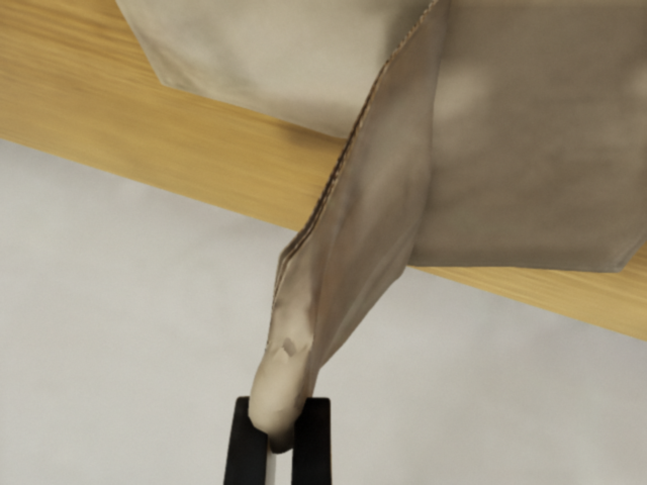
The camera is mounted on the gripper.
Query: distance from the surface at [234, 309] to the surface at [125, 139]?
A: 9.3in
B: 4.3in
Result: B
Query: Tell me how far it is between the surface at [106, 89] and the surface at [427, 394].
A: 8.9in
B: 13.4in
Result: A
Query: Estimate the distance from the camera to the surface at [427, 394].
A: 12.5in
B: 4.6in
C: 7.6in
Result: A
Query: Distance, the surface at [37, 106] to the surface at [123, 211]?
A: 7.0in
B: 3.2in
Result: B
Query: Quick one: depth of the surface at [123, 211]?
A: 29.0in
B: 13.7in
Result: B
